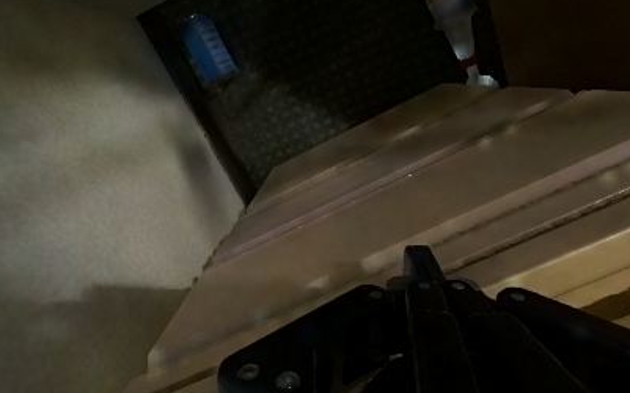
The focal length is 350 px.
Tell me: point column 153, row 118 or the drawer at pixel column 368, row 168, which is nearer the camera?
the drawer at pixel column 368, row 168
Is point column 43, row 280 less than 50 cm away from where the picture was taken? (Y/N)
Y
Depth to point column 553, row 290, please.
14.2 cm
Can you tell me which is farther away, point column 315, row 213 or point column 509, row 301?
point column 315, row 213
Which is at a greater distance from the camera, point column 98, row 85 or point column 10, row 62?
point column 98, row 85
